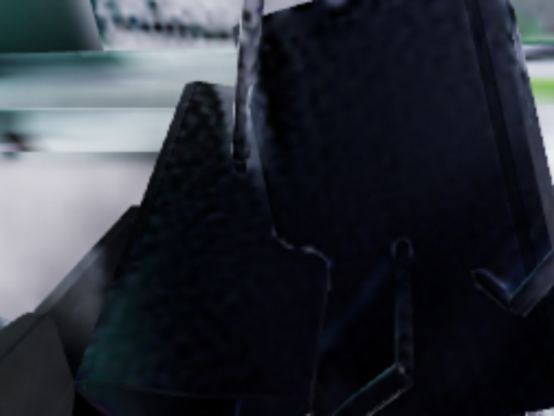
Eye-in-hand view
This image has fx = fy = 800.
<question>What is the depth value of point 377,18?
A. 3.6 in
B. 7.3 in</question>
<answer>A</answer>
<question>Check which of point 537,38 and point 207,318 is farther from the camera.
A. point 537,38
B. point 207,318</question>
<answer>A</answer>
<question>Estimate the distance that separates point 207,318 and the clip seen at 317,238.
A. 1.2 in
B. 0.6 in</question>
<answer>B</answer>
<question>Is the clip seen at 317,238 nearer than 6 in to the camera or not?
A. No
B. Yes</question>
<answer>B</answer>
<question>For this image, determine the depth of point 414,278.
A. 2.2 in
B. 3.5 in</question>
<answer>B</answer>
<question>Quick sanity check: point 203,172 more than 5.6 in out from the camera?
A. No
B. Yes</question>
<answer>A</answer>
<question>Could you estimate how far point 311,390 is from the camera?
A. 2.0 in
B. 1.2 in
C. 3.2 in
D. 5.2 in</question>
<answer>C</answer>
